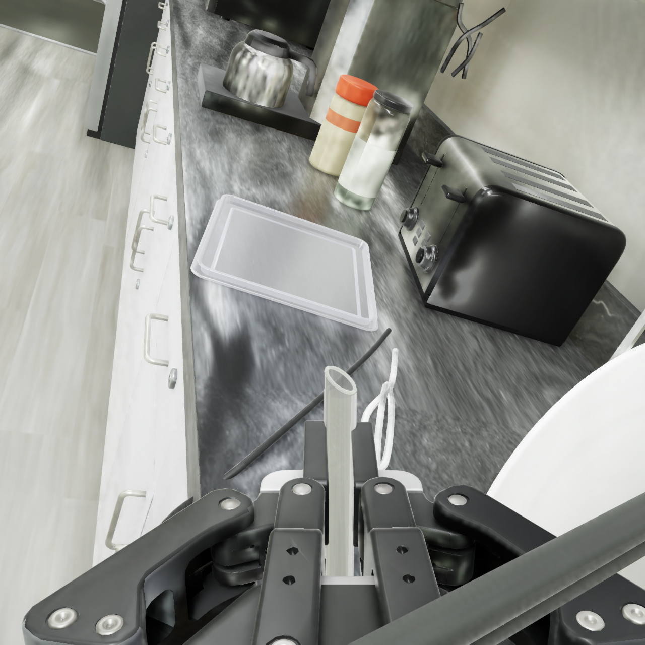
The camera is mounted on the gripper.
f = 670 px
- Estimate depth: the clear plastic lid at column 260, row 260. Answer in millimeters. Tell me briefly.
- Estimated at 873 mm.
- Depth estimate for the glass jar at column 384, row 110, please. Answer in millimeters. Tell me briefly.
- About 1084 mm from the camera.
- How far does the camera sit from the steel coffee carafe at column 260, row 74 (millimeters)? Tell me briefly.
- Estimated at 1340 mm.
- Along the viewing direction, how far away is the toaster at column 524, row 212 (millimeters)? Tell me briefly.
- Maybe 861 mm.
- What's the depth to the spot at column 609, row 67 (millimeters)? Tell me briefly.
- Around 1088 mm.
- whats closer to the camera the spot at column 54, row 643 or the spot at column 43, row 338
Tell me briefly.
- Closer: the spot at column 54, row 643
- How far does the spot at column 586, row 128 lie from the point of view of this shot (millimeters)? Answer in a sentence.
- It's roughly 1111 mm from the lens.
